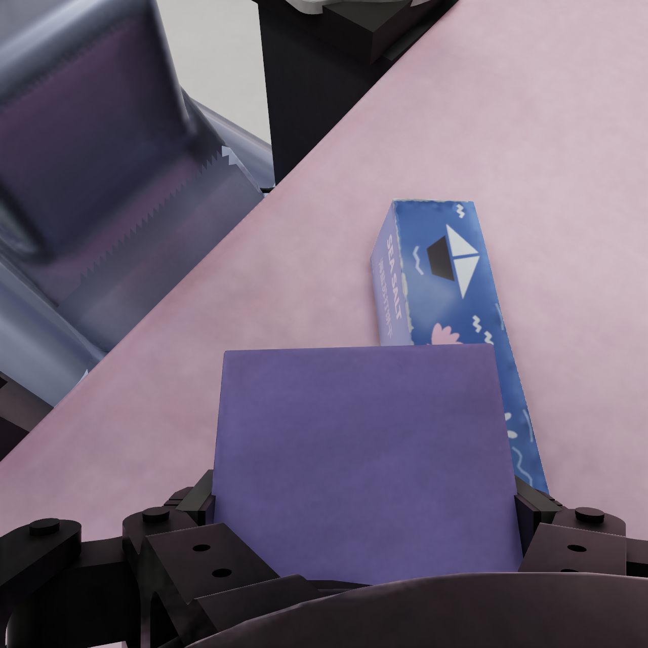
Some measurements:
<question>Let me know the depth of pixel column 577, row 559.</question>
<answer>2.8 in</answer>
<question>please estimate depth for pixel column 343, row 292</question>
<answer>12.4 in</answer>
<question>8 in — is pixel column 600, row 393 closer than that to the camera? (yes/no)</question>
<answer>no</answer>
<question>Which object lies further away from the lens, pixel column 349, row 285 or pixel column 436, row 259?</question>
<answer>pixel column 349, row 285</answer>
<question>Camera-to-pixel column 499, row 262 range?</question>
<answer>12.9 in</answer>
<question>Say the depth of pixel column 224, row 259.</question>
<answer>12.8 in</answer>
